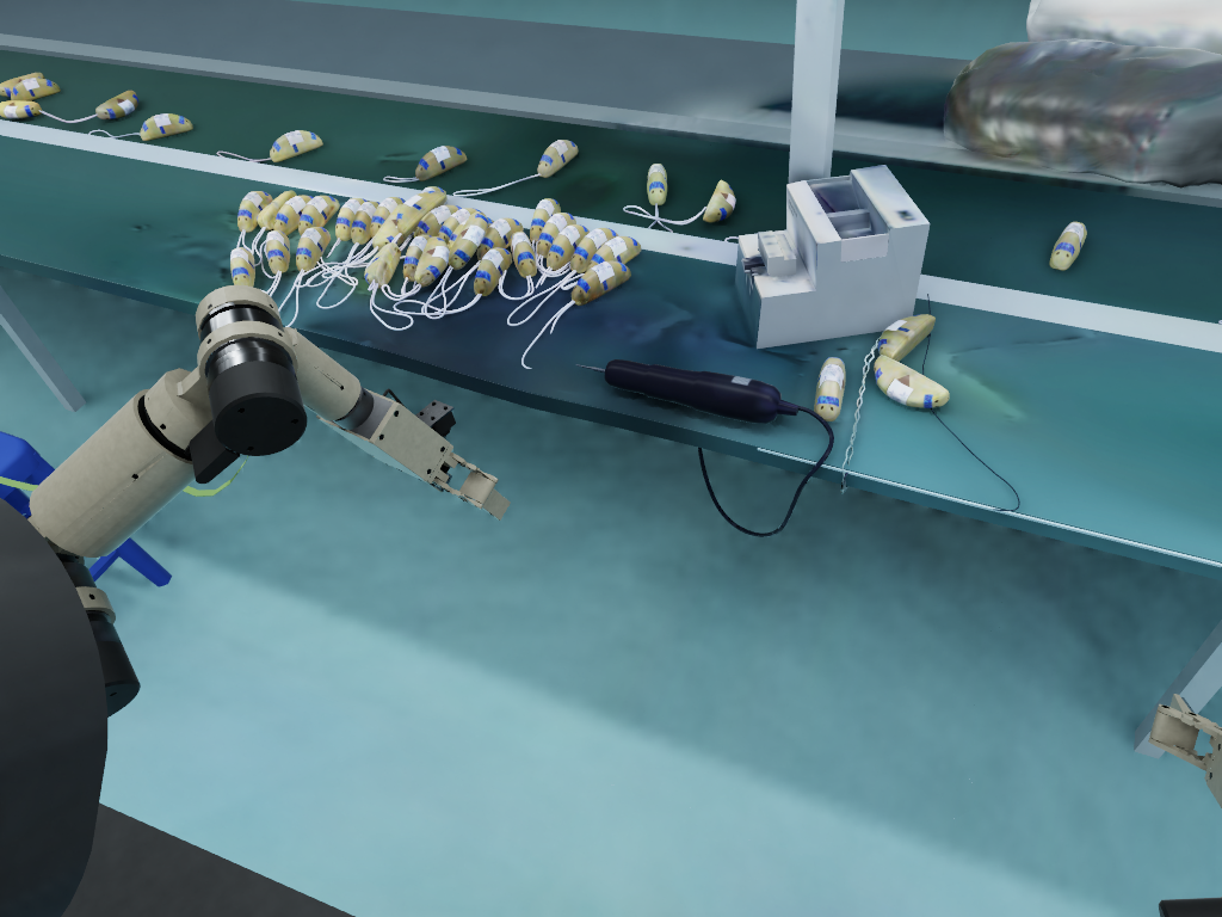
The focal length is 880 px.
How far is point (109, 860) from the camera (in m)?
0.218
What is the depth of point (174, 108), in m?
1.716
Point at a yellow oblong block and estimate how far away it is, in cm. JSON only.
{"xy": [610, 270], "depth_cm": 116.0}
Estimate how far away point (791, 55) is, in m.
1.601
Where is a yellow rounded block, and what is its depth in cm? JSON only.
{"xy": [297, 140], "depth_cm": 152.1}
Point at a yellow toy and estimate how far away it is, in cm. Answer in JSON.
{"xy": [451, 157], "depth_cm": 144.3}
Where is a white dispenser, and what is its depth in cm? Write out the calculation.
Pixel: (812, 264)
Endpoints: (736, 269), (927, 241)
Size in pixels = √((927 - 736)² + (269 - 241)²) = 193 px
True size ≈ 21.9 cm
Depth = focal length × true size / size in pixels = 880 × 21.9 / 193 = 99.9 cm
